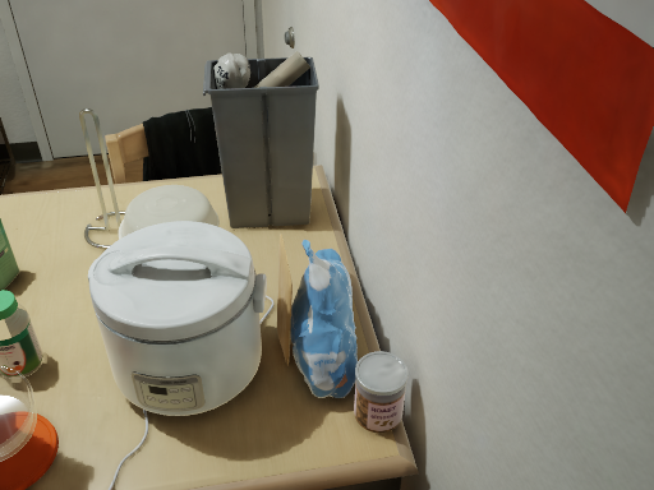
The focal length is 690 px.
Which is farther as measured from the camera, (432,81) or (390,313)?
(390,313)

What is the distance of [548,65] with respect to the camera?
1.883ft

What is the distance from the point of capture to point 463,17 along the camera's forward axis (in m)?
0.744

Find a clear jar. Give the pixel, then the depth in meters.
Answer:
(382,417), 1.120 meters

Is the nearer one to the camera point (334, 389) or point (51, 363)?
point (334, 389)

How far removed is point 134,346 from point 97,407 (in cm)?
21.8

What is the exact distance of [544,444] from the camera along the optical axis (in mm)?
680

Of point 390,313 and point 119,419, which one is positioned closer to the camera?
point 119,419

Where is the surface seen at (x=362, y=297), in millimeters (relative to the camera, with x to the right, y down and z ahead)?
(72, 109, 1409)

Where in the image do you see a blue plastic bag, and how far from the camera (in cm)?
(318, 319), 116.4 cm

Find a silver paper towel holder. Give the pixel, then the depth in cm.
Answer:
(100, 195), 149.5 cm

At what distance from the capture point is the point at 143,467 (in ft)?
3.588

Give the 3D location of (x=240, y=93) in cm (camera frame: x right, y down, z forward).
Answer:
(-17.0, -29.8, 135.1)

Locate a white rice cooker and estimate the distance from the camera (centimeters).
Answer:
(179,357), 104.9 centimeters

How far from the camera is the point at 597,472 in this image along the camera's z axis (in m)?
0.585

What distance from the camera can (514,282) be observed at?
708mm

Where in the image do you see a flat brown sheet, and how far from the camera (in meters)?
(288, 286), 1.151 meters

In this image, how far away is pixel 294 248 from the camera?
60.00 inches

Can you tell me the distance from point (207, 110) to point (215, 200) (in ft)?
0.898

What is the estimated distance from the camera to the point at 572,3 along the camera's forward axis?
1.726 feet

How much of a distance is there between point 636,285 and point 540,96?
187 millimetres

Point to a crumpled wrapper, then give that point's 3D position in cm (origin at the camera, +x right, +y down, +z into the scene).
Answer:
(229, 72), at (-19.8, -35.1, 139.0)

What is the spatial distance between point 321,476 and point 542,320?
0.565m
